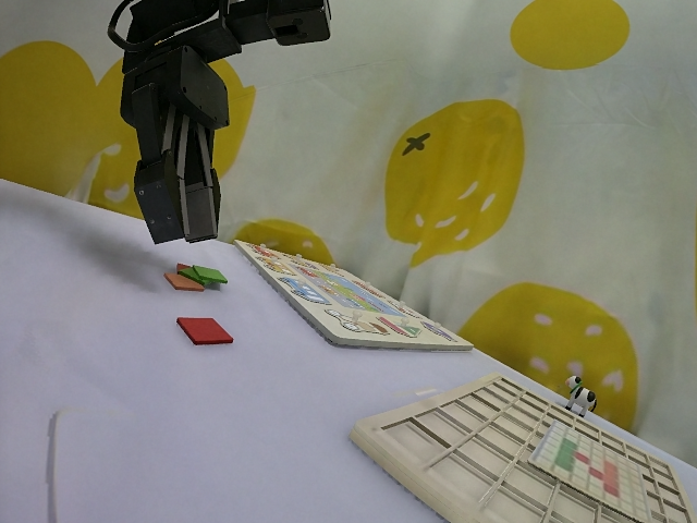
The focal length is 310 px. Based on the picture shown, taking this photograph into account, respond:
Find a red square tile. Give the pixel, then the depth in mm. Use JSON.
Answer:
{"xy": [202, 331], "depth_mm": 157}

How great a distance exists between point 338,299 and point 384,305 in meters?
0.090

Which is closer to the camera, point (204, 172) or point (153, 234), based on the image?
point (153, 234)

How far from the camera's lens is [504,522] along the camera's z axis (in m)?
0.076

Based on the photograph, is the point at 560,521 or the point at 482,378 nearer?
the point at 560,521

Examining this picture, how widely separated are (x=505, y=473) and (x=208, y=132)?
30.9cm

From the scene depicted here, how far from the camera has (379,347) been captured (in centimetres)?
26.1

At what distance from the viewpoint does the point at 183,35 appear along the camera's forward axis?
6.67 inches

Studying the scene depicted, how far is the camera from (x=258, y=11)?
16.8 centimetres

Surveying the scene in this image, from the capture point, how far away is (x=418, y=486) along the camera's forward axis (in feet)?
0.314

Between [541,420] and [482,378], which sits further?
[482,378]

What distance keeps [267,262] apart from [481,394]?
11.38 inches

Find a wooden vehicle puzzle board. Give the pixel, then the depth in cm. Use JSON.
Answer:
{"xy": [347, 302], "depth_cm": 34.7}

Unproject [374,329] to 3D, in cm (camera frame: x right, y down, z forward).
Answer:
(2.3, 6.1, 27.6)

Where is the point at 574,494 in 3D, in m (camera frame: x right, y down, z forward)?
(0.113, 0.117, 0.096)

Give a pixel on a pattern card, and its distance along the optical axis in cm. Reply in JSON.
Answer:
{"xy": [606, 465], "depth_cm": 12.1}

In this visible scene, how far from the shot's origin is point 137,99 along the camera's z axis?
14.8 centimetres

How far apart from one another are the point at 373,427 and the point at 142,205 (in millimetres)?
183

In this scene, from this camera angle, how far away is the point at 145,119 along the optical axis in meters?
0.153

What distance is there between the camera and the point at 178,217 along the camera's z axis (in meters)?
0.172
